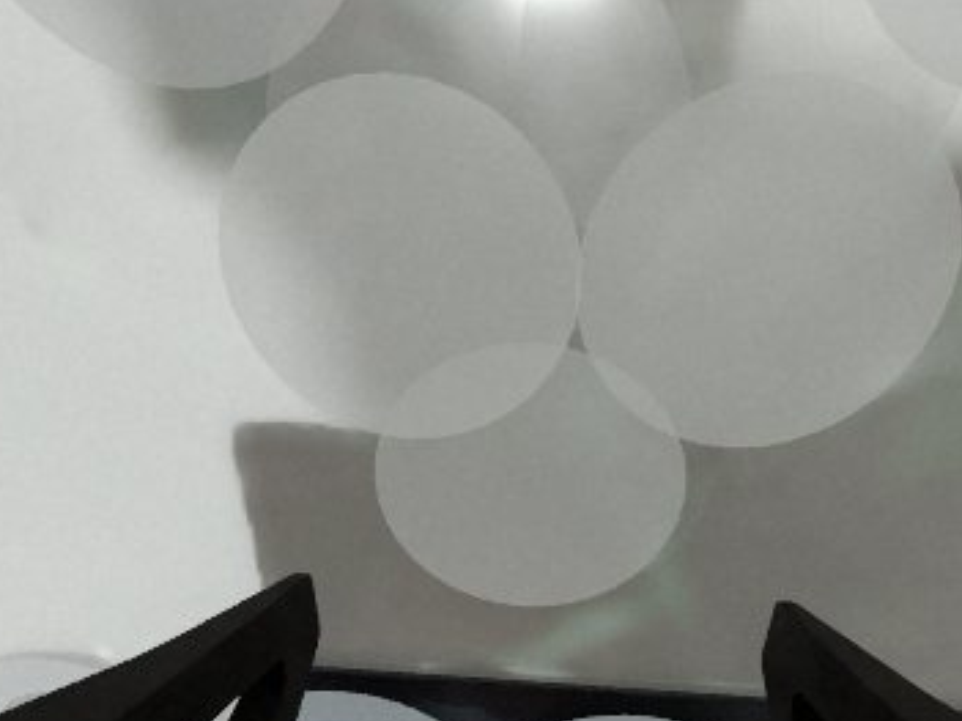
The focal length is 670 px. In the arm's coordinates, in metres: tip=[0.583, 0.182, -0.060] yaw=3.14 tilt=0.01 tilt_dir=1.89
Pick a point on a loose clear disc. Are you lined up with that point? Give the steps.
Loose clear disc: at (530, 522)
Where the gripper would land: (544, 526)
Gap right in the image ≈ -0.003 m
Gap up in the image ≈ 0.001 m
Image right, in the arm's axes = (cos(yaw), sin(yaw)) = (cos(3.14), sin(3.14)) = (-1.000, 0.002)
Image up, in the arm's axes = (-sin(yaw), cos(yaw)) = (-0.002, -1.000)
Move = gap right · image right + gap up · image up = -0.003 · (-1.000, 0.002) + 0.001 · (-0.002, -1.000) = (0.003, -0.001) m
New position = tip + move = (0.583, 0.182) + (0.003, -0.001) = (0.586, 0.181) m
Distance to move = √(0.003² + (-0.001)²) = 0.003 m
Lined up (within 0.02 m)? 0.003 < 0.02, so yes
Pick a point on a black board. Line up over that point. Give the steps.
Black board: at (461, 705)
Where the gripper would land: (544, 526)
Gap right in the image ≈ -0.019 m
Gap up in the image ≈ -0.055 m
Image right, in the arm's axes = (cos(yaw), sin(yaw)) = (cos(3.14), sin(3.14)) = (-1.000, 0.002)
Image up, in the arm's axes = (-sin(yaw), cos(yaw)) = (-0.002, -1.000)
Move = gap right · image right + gap up · image up = -0.019 · (-1.000, 0.002) + (-0.055) · (-0.002, -1.000) = (0.019, 0.055) m
New position = tip + move = (0.583, 0.182) + (0.019, 0.055) = (0.602, 0.237) m
Distance to move = √(0.019² + 0.055²) = 0.058 m
Lined up to begin with (within 0.02 m)? 0.058 ≥ 0.02, so no
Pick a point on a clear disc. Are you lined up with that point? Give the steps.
Clear disc: at (393, 215)
Where the gripper would land: (544, 526)
Gap right in the image ≈ -0.025 m
Gap up in the image ≈ 0.062 m
Image right, in the arm's axes = (cos(yaw), sin(yaw)) = (cos(3.14), sin(3.14)) = (-1.000, 0.002)
Image up, in the arm's axes = (-sin(yaw), cos(yaw)) = (-0.002, -1.000)
Move = gap right · image right + gap up · image up = -0.025 · (-1.000, 0.002) + 0.062 · (-0.002, -1.000) = (0.025, -0.062) m
New position = tip + move = (0.583, 0.182) + (0.025, -0.062) = (0.608, 0.120) m
Distance to move = √(0.025² + (-0.062)²) = 0.067 m
Lined up (within 0.02 m)? 0.067 ≥ 0.02, so no
